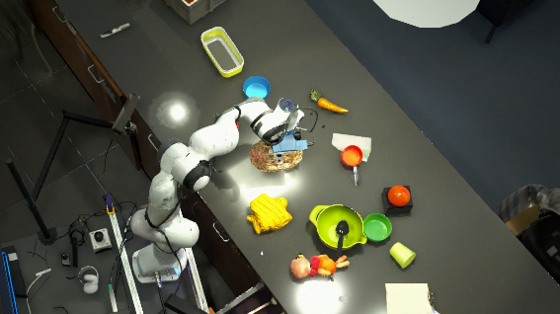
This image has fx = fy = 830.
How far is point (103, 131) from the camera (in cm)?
459.3
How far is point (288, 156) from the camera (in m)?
3.52
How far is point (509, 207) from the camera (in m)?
3.70
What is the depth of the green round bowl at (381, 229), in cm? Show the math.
Physical size: about 11.7 cm
Edge pixels: (377, 213), (377, 241)
Apparent size = 241 - 213 = 28 px
Distance from the camera = focal length * physical size / apparent size = 830 * 11.7 / 28 = 346.8 cm
